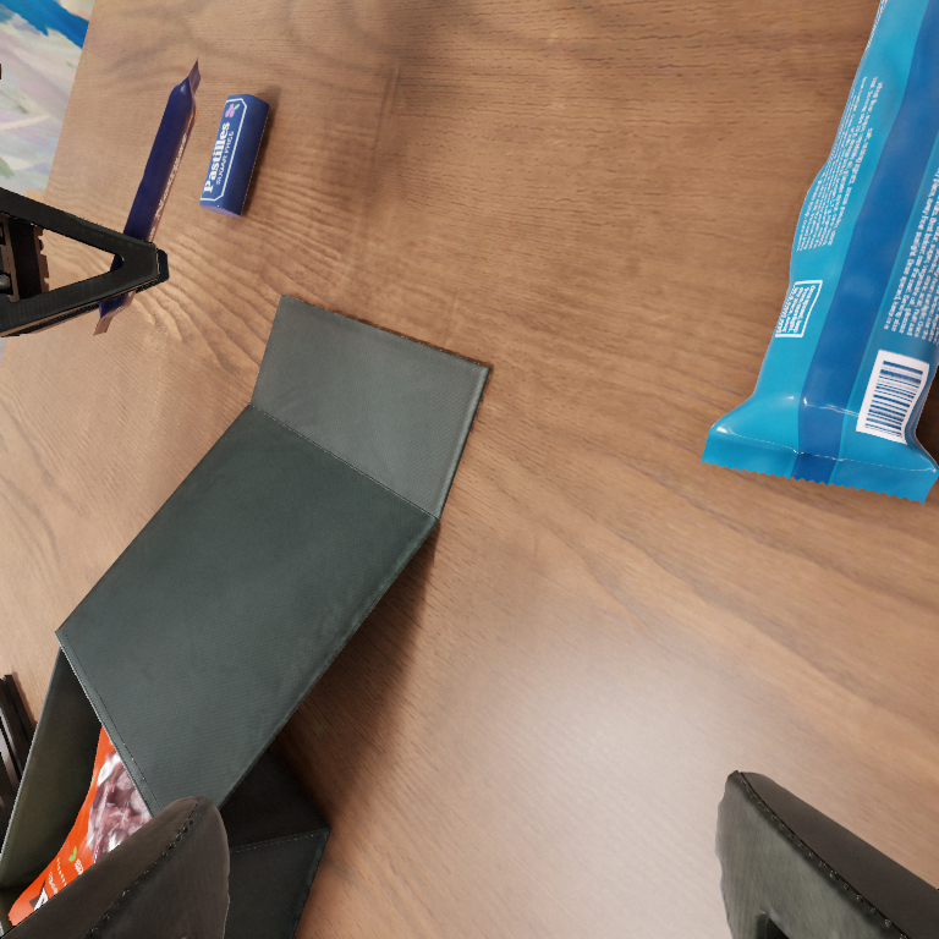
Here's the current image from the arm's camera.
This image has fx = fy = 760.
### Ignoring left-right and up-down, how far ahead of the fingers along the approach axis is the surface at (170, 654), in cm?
27.1 centimeters

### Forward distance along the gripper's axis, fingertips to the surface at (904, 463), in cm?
11.9 centimeters

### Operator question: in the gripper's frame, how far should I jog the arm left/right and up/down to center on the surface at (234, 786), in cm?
9.4 centimeters left, 16.6 centimeters down

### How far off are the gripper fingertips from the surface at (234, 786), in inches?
10.7 inches

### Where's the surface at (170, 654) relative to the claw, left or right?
Left

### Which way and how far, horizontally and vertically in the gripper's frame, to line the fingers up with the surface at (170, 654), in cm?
14.5 centimeters left, 15.1 centimeters down

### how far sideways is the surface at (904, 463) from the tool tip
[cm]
12.2 centimeters right

